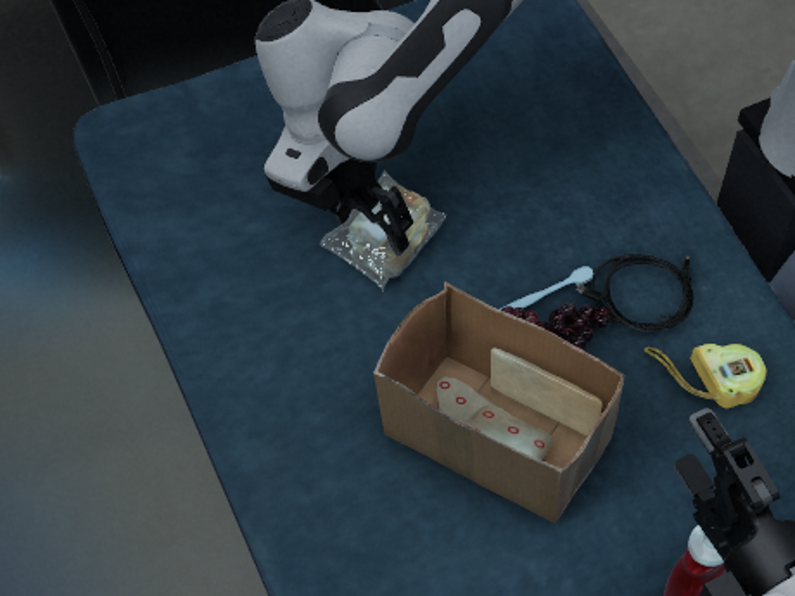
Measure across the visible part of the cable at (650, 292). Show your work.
Real span: about 14.0 cm
Opposite edges: (579, 292), (693, 292)
Apparent span = 693 - 579 = 114 px
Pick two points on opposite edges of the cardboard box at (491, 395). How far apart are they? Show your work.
Real span: about 26.7 cm
Opposite edges: (389, 341), (601, 454)
Apparent span = sqrt((601 - 389)^2 + (454 - 341)^2) = 240 px
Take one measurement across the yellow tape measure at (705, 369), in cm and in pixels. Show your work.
Real span: about 6.6 cm
Opposite edges: (705, 343), (705, 398)
Apparent span = 398 - 343 = 55 px
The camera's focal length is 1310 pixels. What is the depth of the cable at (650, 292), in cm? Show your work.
Distance = focal length * real span / apparent span = 1310 * 14.0 / 114 = 160.9 cm
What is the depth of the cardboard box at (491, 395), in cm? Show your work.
Distance = focal length * real span / apparent span = 1310 * 26.7 / 240 = 145.7 cm
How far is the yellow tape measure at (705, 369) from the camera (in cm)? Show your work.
Distance = focal length * real span / apparent span = 1310 * 6.6 / 55 = 157.2 cm
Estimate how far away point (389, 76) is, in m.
1.30
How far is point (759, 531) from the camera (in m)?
1.11
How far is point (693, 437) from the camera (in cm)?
152.8
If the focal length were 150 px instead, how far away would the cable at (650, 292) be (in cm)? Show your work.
Distance = focal length * real span / apparent span = 150 * 14.0 / 114 = 18.4 cm
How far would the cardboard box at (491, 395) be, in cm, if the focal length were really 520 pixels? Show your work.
Distance = focal length * real span / apparent span = 520 * 26.7 / 240 = 57.9 cm
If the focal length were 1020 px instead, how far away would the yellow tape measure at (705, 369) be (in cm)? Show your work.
Distance = focal length * real span / apparent span = 1020 * 6.6 / 55 = 122.4 cm
